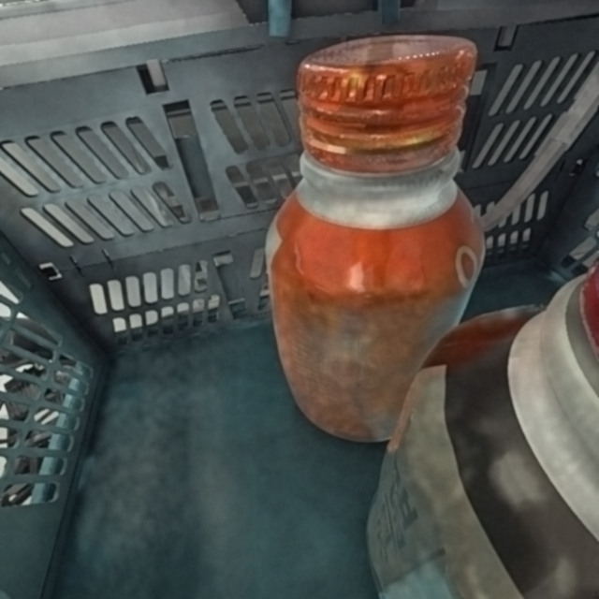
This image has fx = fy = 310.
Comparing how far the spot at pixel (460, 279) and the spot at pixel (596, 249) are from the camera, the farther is the spot at pixel (596, 249).
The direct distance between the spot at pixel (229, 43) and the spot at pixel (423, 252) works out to 4 inches.
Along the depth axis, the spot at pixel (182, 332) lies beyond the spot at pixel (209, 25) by 3 inches.
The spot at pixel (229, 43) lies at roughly 4 inches from the camera.
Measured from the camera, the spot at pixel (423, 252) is 3 inches away.
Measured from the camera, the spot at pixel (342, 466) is 5 inches away.
